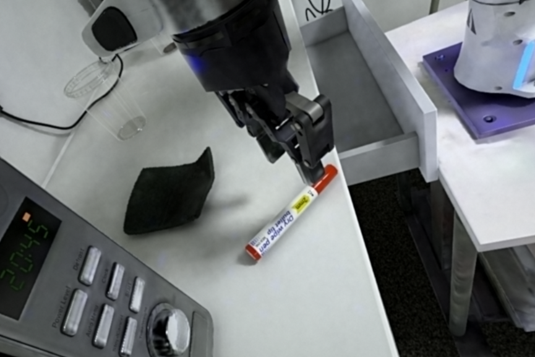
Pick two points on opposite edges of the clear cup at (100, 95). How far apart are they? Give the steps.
True size ≈ 15.7 cm
Opposite edges: (82, 70), (132, 137)
Size in the image = sqrt((132 - 82)^2 + (137 - 70)^2) = 84 px
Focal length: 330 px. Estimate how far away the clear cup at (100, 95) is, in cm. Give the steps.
Depth = focal length * true size / size in the image = 330 * 15.7 / 84 = 61.7 cm
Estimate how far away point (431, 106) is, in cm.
45.4
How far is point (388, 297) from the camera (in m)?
1.100
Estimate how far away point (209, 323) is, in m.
0.299
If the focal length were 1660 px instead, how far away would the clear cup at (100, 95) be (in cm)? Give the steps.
Depth = focal length * true size / size in the image = 1660 * 15.7 / 84 = 310.3 cm
